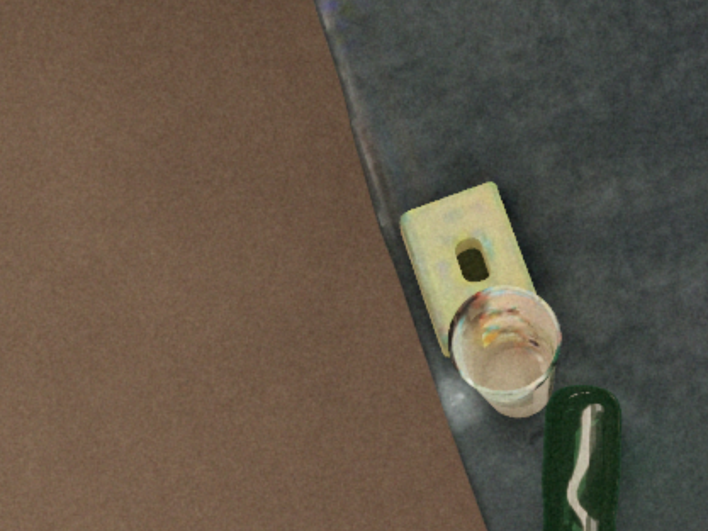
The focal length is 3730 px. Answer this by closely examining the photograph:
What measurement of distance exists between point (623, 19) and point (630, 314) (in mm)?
247

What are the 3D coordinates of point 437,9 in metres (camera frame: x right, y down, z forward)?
(0.066, -0.203, 2.952)

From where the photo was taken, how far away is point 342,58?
115.78 inches

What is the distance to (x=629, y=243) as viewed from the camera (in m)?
2.879

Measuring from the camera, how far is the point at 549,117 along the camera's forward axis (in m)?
2.917

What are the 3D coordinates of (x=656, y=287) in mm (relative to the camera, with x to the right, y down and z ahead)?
(232, 17, 2866)

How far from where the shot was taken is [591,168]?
2.901m

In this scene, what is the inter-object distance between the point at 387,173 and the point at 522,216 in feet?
0.362

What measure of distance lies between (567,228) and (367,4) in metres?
0.247

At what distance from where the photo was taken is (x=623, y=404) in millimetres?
2835

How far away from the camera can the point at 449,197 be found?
286.5 centimetres

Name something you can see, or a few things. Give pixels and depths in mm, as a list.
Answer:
- white cup [515,370]: 2840 mm

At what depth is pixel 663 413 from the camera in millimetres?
2831

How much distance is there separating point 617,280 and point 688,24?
22.2 cm

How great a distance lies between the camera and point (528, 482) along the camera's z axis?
9.241 ft
